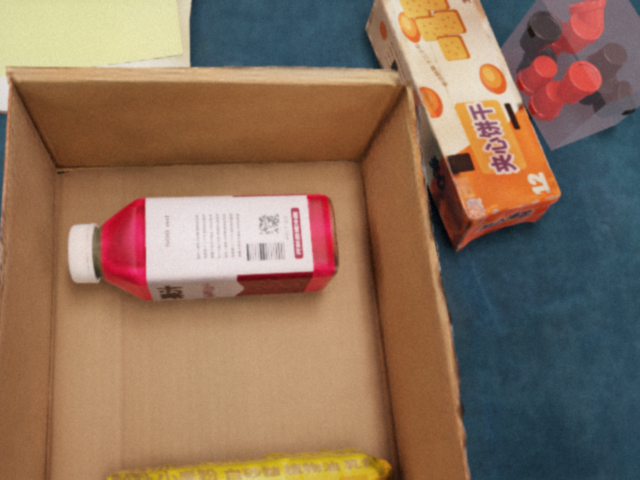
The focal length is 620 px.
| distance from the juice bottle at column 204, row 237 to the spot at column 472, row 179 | 21.4 centimetres. |
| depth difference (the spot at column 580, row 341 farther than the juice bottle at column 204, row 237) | 9.5 centimetres. |
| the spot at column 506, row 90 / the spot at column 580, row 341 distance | 21.9 centimetres. |
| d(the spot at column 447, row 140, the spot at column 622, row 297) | 21.1 centimetres. |
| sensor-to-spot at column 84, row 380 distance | 43.7 centimetres. |
